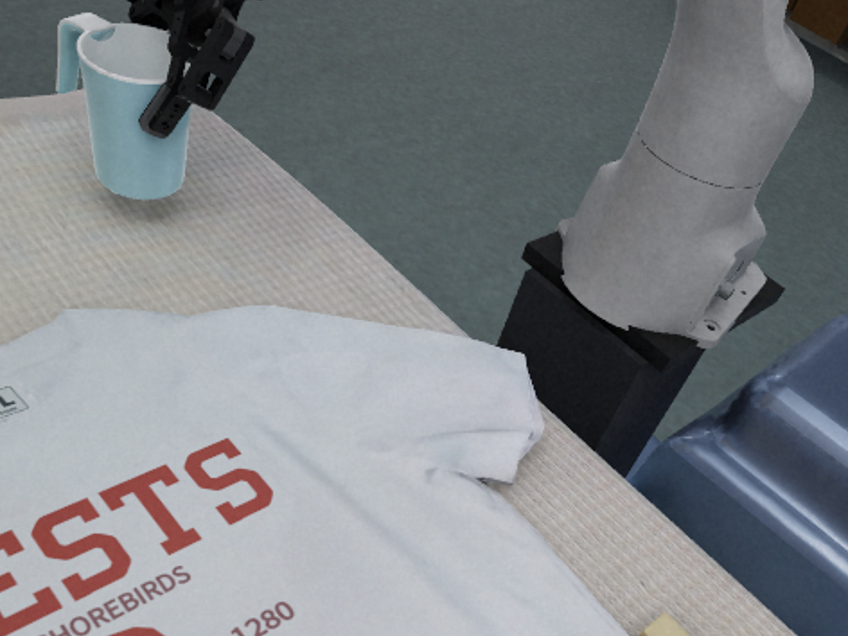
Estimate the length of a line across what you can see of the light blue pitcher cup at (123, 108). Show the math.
Physical size ≈ 12.2 cm
Opposite edges: (123, 23), (123, 195)
Apparent size = 195 - 23 = 172 px
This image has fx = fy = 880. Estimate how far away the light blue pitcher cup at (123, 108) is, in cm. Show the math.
Distance from the camera = focal length * physical size / apparent size = 880 * 12.2 / 172 = 62.4 cm
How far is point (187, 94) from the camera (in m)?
0.586
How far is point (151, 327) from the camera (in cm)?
62.4
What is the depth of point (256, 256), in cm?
71.1
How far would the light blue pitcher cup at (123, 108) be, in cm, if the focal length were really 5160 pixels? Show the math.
Distance from the camera = focal length * physical size / apparent size = 5160 * 12.2 / 172 = 366.0 cm
